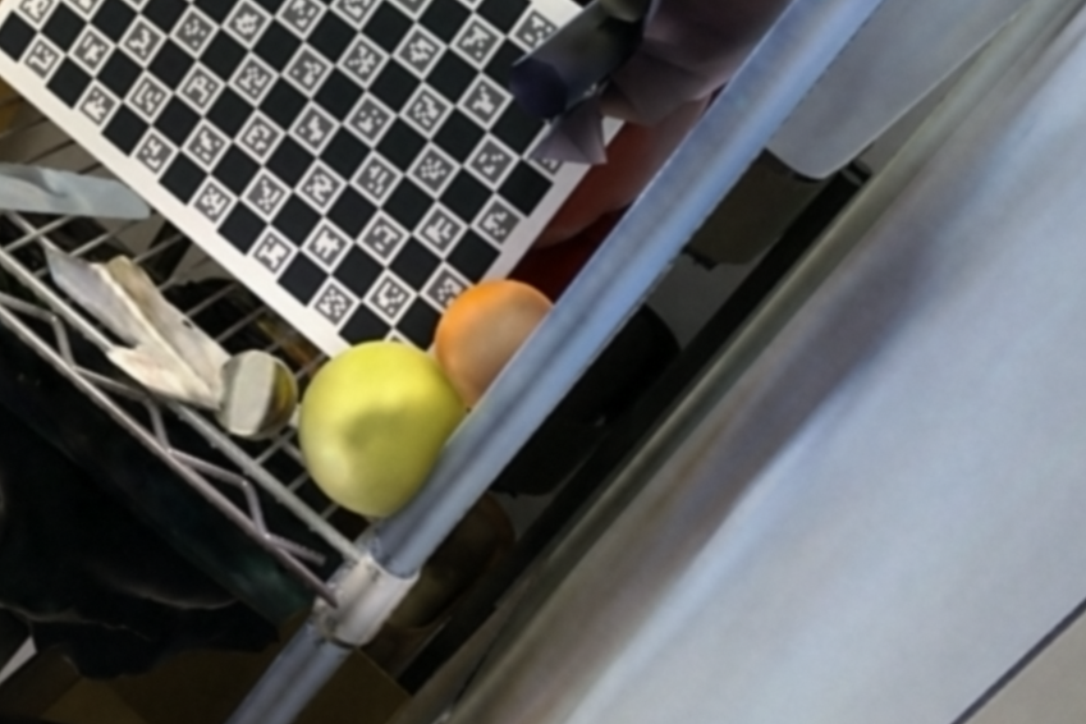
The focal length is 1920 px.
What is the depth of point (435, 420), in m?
0.859
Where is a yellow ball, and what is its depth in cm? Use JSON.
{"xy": [389, 407], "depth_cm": 85.6}
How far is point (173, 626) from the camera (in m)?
1.225
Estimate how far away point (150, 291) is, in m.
0.950
